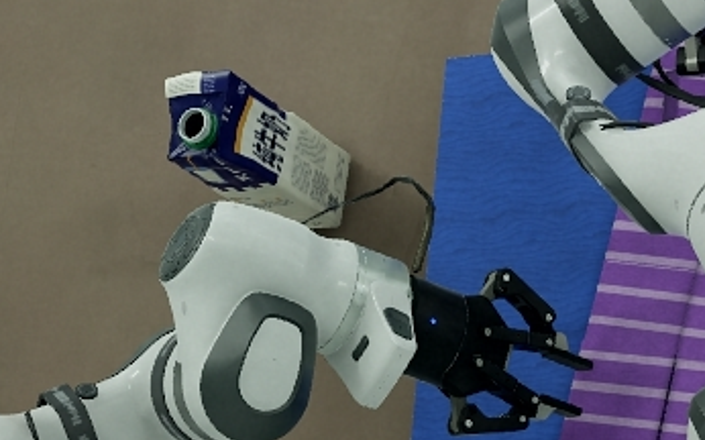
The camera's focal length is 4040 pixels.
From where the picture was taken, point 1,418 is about 2.96 metres away.
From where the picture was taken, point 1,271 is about 3.68 metres away.
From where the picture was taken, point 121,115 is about 3.68 metres away.
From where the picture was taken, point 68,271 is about 3.65 metres away.
